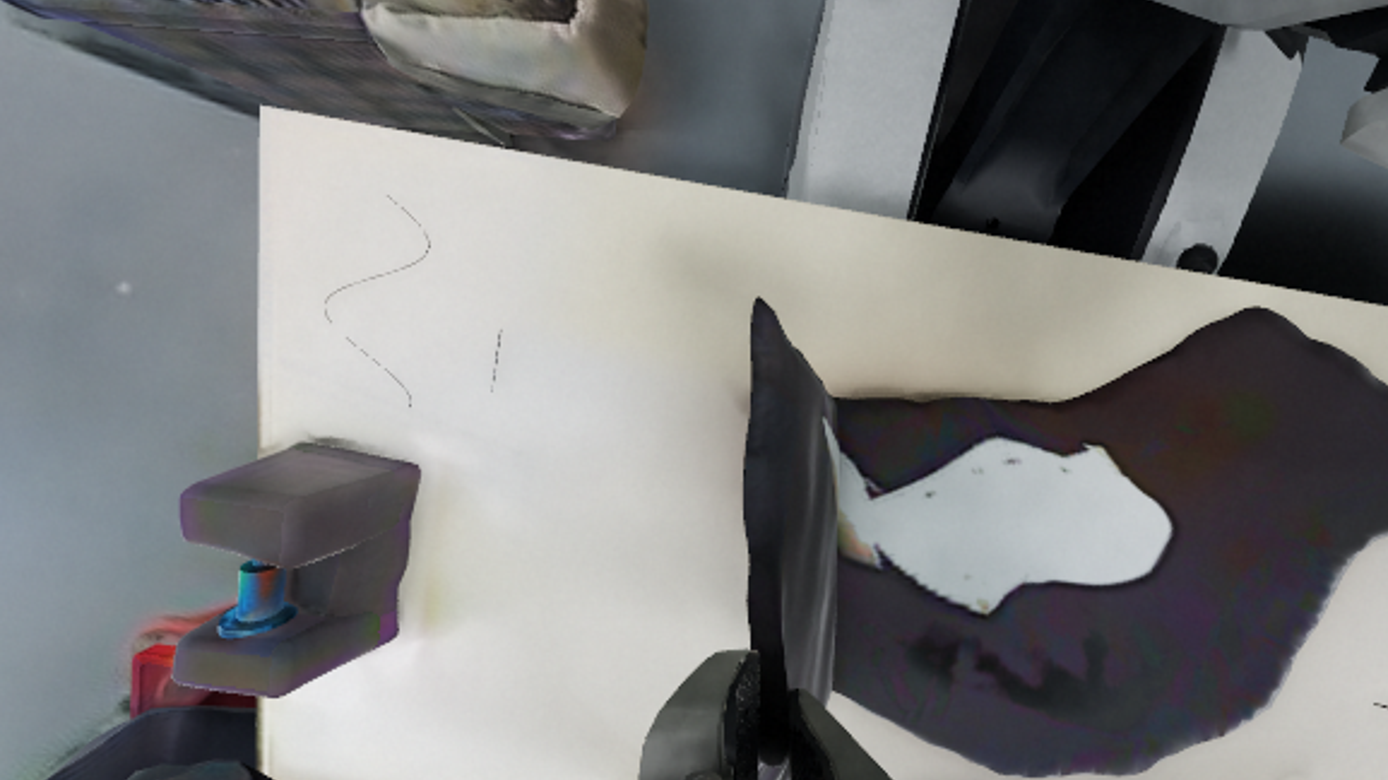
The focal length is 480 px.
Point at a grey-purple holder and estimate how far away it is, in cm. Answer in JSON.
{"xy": [280, 634], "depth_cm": 25.2}
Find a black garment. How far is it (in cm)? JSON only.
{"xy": [932, 578], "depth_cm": 29.6}
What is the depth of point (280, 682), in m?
0.247
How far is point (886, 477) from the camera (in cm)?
28.3
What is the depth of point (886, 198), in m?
0.594
